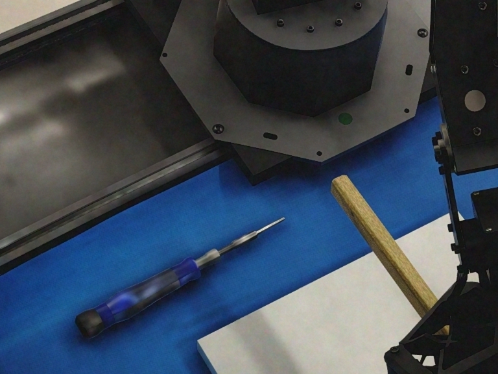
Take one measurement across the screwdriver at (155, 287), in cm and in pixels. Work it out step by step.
Real span ≈ 17.6 cm
Opposite edges: (77, 329), (284, 220)
Span in pixels = sqrt((284 - 77)^2 + (329 - 220)^2) = 234 px
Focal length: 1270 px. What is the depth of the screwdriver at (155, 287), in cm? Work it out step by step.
Distance = focal length * real span / span in pixels = 1270 * 17.6 / 234 = 95.5 cm
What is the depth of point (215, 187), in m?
0.962
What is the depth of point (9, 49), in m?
1.012
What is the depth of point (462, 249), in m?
0.652
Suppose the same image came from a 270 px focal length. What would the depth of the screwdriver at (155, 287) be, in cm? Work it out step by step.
Distance = focal length * real span / span in pixels = 270 * 17.6 / 234 = 20.3 cm
